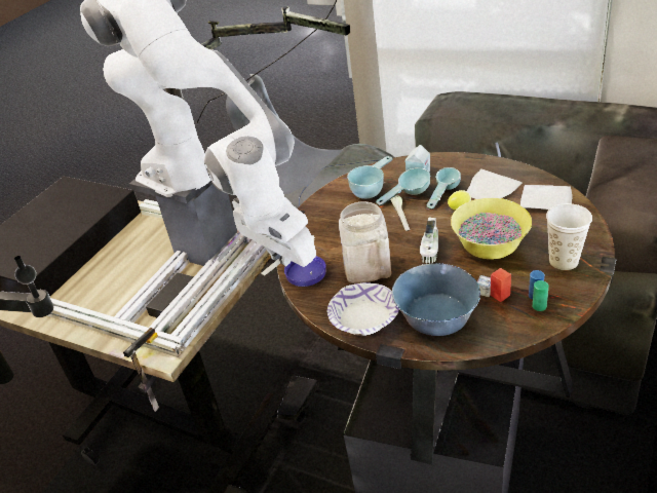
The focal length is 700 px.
the patterned cup at (566, 257) z distance from camera ... 148 centimeters
farther item, the spot at pixel (519, 126) vs the patterned white purple dish at (352, 301) ... the spot at pixel (519, 126)
depth at the blue bowl at (442, 291) ... 149 centimeters
the patterned white purple dish at (352, 301) distance from the patterned cup at (566, 257) ... 46 centimeters
more distant of the yellow bowl at (465, 213) / the spot at pixel (652, 113) ... the spot at pixel (652, 113)
the spot at pixel (77, 420) z-depth ... 261 centimeters
far object the spot at pixel (99, 380) vs the spot at pixel (432, 355) ... the spot at pixel (99, 380)
